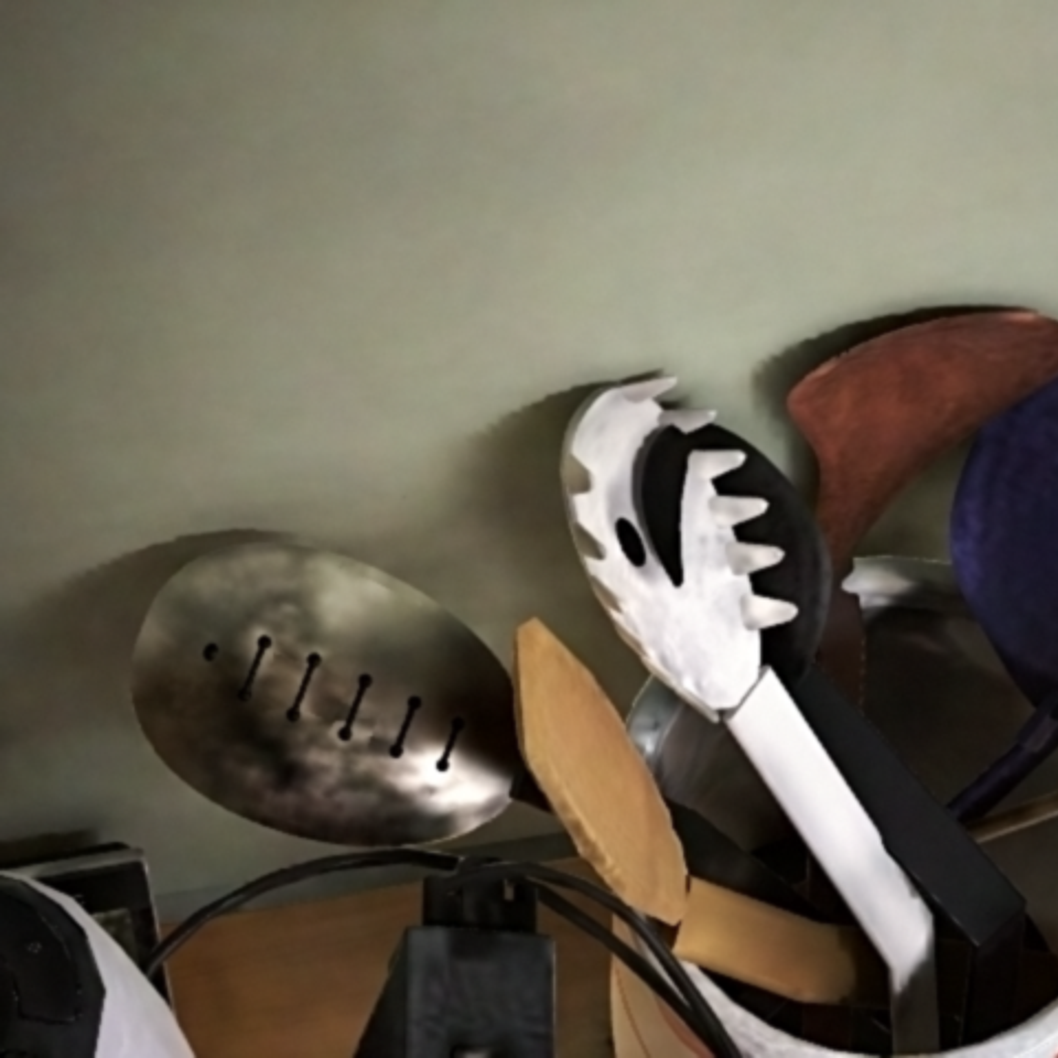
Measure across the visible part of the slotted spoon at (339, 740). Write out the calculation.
True size ~ 6.5 cm
Opposite edges: (307, 839), (394, 577)
Size in the image = sqrt((394 - 307)**2 + (839 - 577)**2) = 276 px
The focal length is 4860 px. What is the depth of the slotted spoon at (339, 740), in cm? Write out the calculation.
Depth = focal length * true size / size in the image = 4860 * 6.5 / 276 = 114.5 cm
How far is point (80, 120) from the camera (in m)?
0.961
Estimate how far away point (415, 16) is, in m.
0.948
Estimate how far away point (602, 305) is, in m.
1.079
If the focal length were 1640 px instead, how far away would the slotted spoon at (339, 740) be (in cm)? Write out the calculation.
Depth = focal length * true size / size in the image = 1640 * 6.5 / 276 = 38.6 cm
